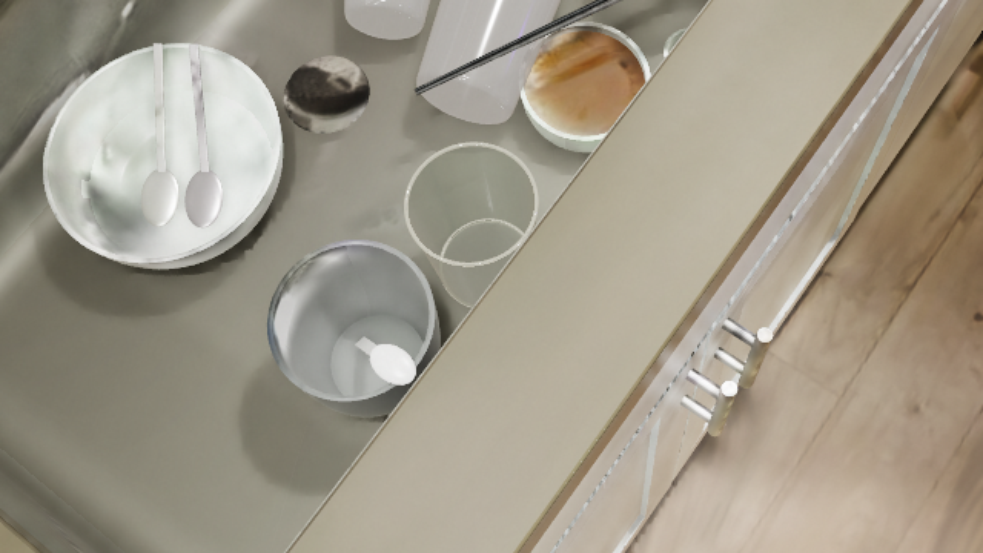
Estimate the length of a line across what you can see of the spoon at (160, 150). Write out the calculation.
Actual span: about 13.5 cm
Endpoints: (160, 43), (160, 226)
Apparent span = 226 - 43 = 183 px
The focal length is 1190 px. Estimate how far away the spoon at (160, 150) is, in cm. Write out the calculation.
Distance = focal length * actual span / apparent span = 1190 * 13.5 / 183 = 87.8 cm
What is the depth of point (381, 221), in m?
0.878
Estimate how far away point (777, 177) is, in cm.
65.7
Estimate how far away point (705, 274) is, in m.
0.641
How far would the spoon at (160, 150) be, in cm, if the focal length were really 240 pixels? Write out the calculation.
Distance = focal length * actual span / apparent span = 240 * 13.5 / 183 = 17.7 cm
